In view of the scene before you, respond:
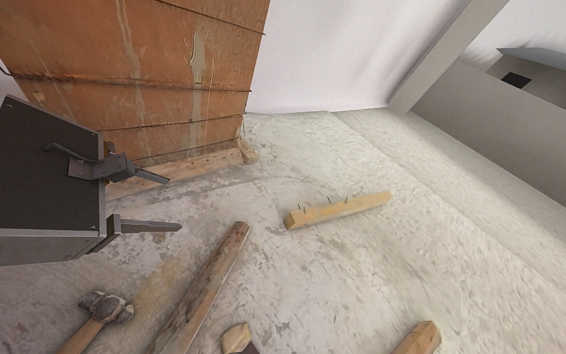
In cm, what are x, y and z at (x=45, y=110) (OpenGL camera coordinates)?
(-26.8, 7.5, -19.3)

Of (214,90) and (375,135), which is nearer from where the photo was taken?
(214,90)

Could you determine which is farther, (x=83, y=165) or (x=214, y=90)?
(x=214, y=90)

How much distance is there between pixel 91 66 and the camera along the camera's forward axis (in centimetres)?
27.4

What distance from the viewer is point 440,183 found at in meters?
1.286

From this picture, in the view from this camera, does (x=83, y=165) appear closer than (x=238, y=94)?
Yes

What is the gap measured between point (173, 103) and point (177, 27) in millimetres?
143

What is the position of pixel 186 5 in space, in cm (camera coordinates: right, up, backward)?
(-16.6, 29.6, -29.5)

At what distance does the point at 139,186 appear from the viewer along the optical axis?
1.420 ft

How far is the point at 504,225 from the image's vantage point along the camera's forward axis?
1189mm

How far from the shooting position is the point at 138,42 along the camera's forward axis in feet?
0.948

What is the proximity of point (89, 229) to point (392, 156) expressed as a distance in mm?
1542

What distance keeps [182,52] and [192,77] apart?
0.049m

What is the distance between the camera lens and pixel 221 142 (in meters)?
0.573

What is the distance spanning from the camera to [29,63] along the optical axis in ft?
0.777

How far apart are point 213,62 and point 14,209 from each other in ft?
1.259

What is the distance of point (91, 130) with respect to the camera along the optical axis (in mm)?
228
